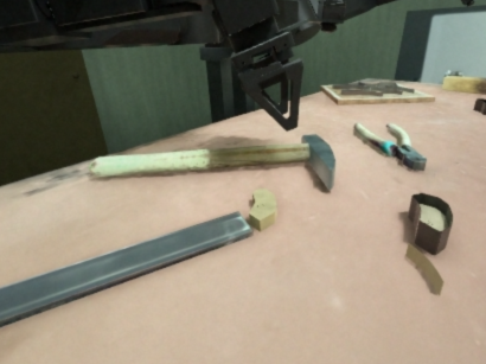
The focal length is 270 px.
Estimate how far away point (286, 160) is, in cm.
36.4
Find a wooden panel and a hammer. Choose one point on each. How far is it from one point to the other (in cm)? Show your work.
Wooden panel: pixel (403, 94), depth ≈ 71.1 cm
Hammer: pixel (133, 165), depth ≈ 34.3 cm
Offset across the image ≈ 55.9 cm
Depth offset = 71.1 - 34.3 = 36.8 cm
Total distance = √(offset across the image² + depth offset²) = √(55.9² + 36.8²) = 66.9 cm
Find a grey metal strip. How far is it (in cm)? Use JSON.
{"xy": [46, 291], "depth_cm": 19.0}
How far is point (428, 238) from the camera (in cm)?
21.5
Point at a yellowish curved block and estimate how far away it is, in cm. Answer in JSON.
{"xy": [266, 216], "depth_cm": 24.8}
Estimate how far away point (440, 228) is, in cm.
22.6
